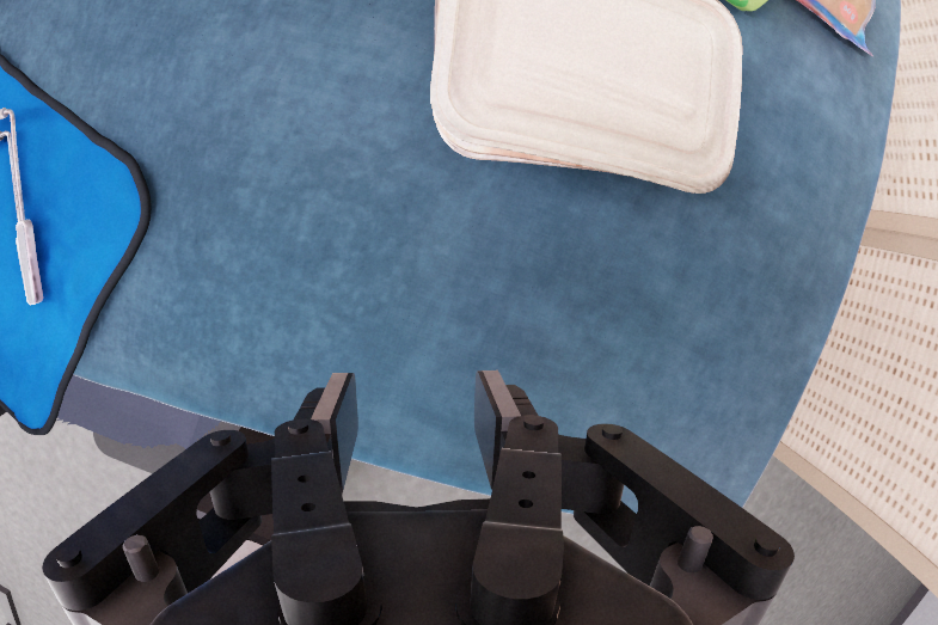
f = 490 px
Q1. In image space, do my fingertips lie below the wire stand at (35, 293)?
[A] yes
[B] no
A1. [A]

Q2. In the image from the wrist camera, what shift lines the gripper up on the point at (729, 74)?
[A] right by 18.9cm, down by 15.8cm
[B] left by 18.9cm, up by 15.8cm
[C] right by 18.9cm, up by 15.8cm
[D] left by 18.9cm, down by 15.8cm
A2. [C]

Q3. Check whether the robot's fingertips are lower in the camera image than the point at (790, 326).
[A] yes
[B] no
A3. [A]

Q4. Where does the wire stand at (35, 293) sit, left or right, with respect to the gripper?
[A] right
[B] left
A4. [B]

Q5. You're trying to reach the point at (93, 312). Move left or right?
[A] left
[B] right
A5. [A]

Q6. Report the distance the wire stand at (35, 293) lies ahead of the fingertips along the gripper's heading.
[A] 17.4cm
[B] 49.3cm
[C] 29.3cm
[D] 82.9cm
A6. [A]

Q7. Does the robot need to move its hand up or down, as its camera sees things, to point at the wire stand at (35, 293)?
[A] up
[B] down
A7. [A]

